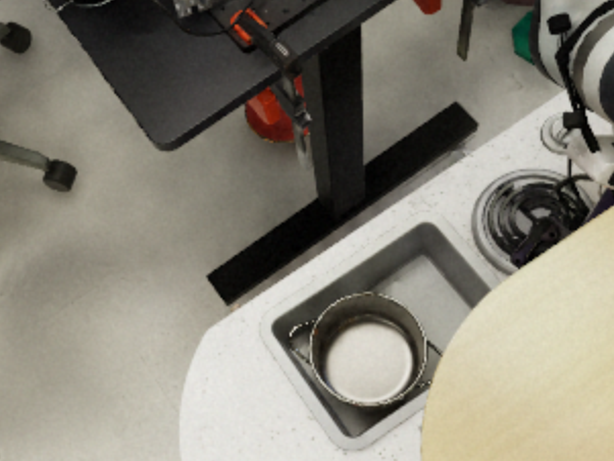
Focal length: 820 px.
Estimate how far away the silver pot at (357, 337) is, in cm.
90.2
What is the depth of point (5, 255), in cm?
167.7
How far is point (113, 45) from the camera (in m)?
0.94
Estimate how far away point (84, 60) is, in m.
1.83
